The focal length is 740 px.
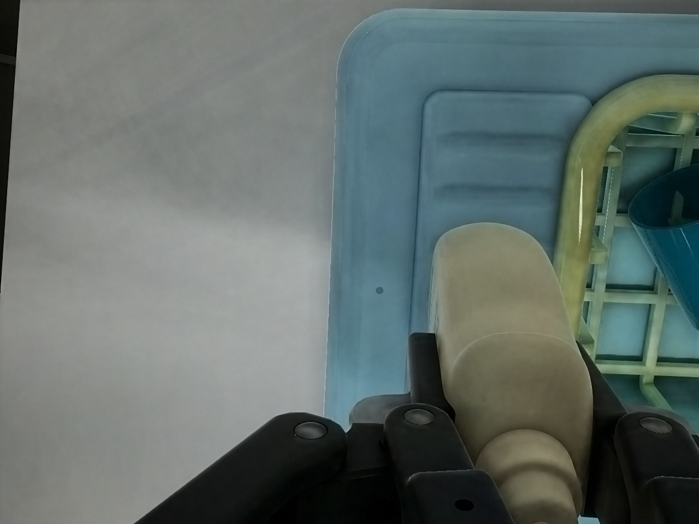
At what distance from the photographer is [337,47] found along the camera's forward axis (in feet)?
1.03

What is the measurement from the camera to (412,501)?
0.317 ft

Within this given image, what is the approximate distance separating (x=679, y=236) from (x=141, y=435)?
26.5 cm

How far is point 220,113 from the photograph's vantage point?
1.060ft

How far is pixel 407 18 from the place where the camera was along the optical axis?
0.22 m

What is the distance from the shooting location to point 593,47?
21.6 centimetres

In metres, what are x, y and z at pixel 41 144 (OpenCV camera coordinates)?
(-0.138, -0.053, 0.330)

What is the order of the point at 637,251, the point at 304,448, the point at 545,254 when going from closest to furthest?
the point at 304,448 < the point at 545,254 < the point at 637,251

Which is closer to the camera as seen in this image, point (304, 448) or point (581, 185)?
point (304, 448)

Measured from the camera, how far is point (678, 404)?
308 mm

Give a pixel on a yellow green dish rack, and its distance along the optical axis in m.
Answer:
(573,251), 0.224 m

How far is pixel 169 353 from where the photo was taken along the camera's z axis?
1.169 feet

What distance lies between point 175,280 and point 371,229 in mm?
144

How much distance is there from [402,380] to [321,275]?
10.5 centimetres

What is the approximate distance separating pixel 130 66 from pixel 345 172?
0.14 metres

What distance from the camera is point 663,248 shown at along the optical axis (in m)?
0.26

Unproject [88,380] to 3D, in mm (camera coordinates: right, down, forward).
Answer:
(-128, 58, 362)

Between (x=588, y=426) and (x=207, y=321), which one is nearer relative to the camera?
(x=588, y=426)
